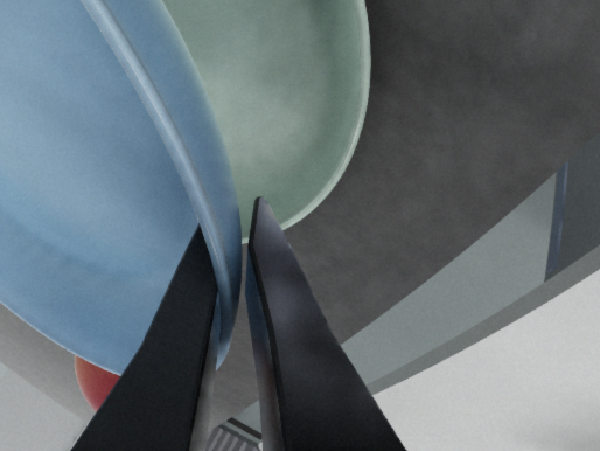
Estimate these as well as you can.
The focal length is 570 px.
### Which is closest to the camera between the spot at (67, 118) and the blue plate located at (6, 159)? Tell me briefly.
The spot at (67, 118), by the look of it.

### Which is closest to the camera between the spot at (270, 67) and the spot at (395, 339)? Tell me briefly.
The spot at (270, 67), by the look of it.

### Which is closest to the camera between the spot at (432, 428) and the spot at (357, 445)? Tell me briefly.
The spot at (357, 445), by the look of it.

### Which is closest to the camera between the spot at (364, 171) and the spot at (262, 332)? Tell me briefly.
The spot at (262, 332), by the look of it.

### How far is the blue plate located at (6, 159) away from the spot at (432, 428)? Tell me briefly.
Looks like 280 millimeters.

